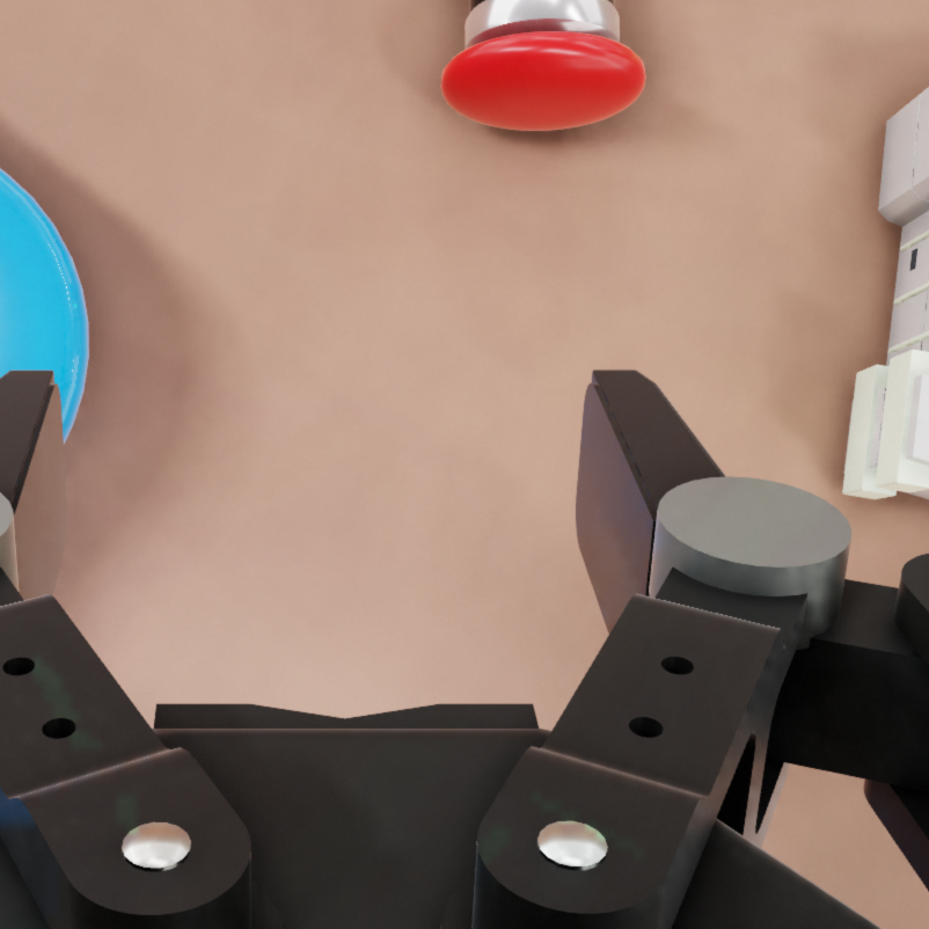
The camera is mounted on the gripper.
[request] How far must the fingertips go to be at pixel (159, 370)?
Options: 125 mm | 255 mm | 179 mm
[reply] 125 mm
[request] Is pixel (840, 169) rightward of where the gripper currently is?
Options: No | Yes
[reply] Yes
[request] Would a 110 mm advance of the TCP along its approach vector fall short of pixel (840, 169)?
Options: Yes | No
[reply] Yes
